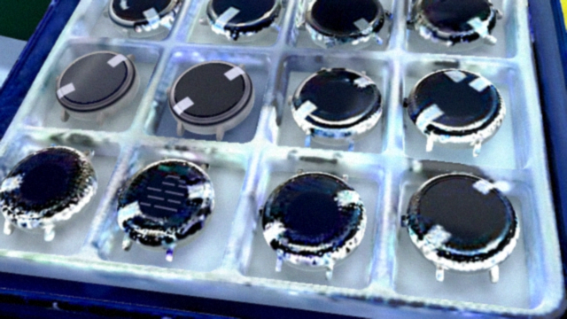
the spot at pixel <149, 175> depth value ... 23.3 centimeters
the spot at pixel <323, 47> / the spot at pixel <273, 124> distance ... 6.1 centimeters
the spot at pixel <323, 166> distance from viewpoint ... 23.5 centimeters
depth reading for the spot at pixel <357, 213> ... 21.3 centimeters
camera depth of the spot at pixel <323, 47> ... 28.0 centimeters
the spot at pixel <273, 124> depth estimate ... 25.0 centimeters
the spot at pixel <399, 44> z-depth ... 26.7 centimeters
